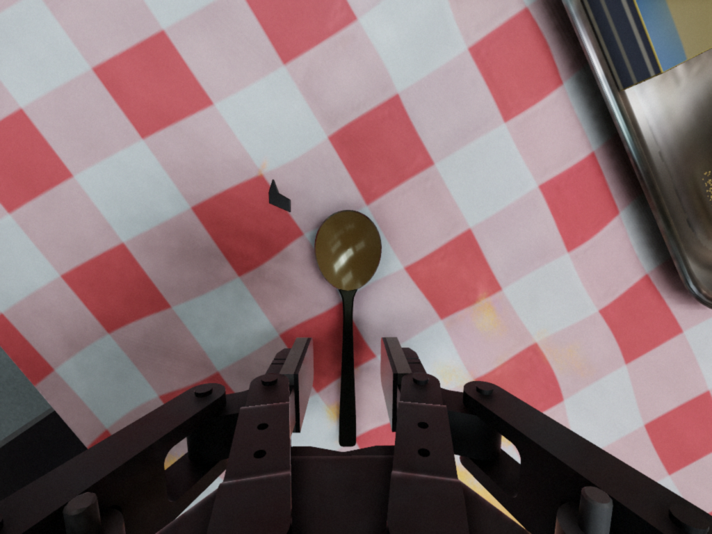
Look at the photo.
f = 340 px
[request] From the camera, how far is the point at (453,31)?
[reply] 168 mm
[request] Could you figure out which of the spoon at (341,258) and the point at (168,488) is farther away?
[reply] the spoon at (341,258)
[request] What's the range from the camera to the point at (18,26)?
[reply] 162 mm
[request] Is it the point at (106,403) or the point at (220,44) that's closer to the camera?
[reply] the point at (220,44)
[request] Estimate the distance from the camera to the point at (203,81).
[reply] 168 mm
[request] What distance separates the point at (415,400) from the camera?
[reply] 96 mm
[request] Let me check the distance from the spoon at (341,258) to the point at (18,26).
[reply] 191 mm
